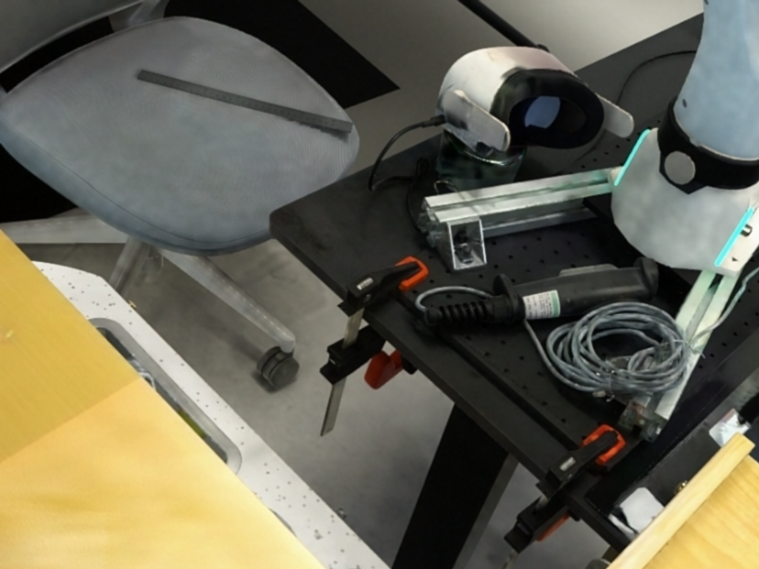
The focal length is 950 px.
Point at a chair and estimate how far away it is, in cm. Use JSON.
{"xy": [92, 125], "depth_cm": 135.6}
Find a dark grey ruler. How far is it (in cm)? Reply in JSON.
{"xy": [247, 101], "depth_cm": 147.0}
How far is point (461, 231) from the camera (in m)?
0.994
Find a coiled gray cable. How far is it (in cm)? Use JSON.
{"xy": [656, 324], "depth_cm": 91.6}
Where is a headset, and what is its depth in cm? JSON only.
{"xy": [482, 100], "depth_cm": 96.3}
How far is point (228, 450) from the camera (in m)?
0.973
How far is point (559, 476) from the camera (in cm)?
81.7
